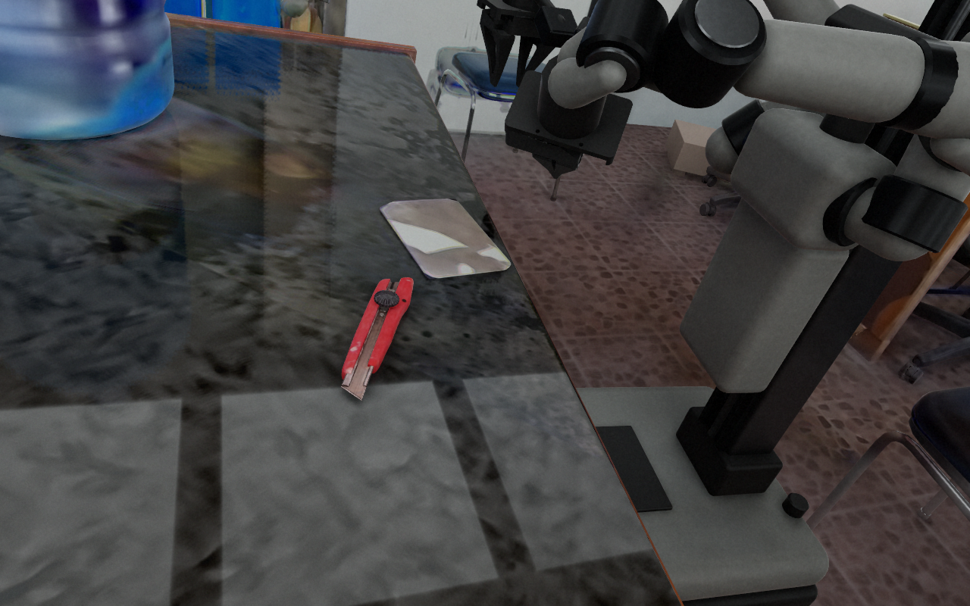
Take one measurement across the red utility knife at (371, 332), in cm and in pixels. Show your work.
Actual span ≈ 3.1 cm
Edges: (358, 326), (391, 342)
Span in pixels = sqrt((391 - 358)^2 + (342 - 326)^2) = 37 px
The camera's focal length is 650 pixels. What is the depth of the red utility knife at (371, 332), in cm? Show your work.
Distance from the camera = focal length * actual span / span in pixels = 650 * 3.1 / 37 = 54.5 cm
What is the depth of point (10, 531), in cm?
36.6
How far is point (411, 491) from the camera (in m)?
0.44
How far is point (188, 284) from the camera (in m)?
0.57
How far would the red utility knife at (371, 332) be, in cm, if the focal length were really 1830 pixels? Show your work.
Distance from the camera = focal length * actual span / span in pixels = 1830 * 3.1 / 37 = 153.3 cm
